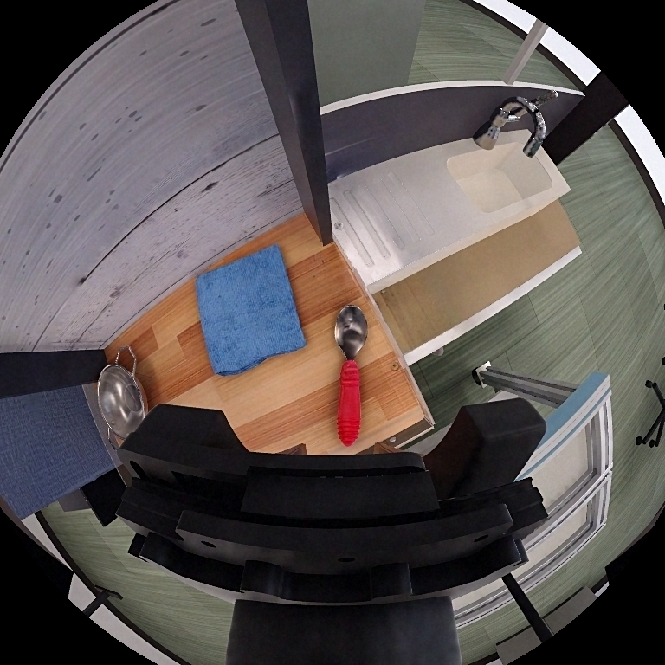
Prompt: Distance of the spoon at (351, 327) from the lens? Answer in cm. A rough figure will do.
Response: 24 centimetres.

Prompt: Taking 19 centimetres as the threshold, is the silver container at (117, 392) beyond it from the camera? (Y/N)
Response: Y.

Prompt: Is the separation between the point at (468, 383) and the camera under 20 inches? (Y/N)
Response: N.

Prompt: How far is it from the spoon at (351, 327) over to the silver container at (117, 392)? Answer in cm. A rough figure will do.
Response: 32 centimetres.

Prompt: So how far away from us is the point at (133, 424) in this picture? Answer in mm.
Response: 249 millimetres.

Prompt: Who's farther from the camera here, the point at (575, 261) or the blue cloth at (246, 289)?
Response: The point at (575, 261).

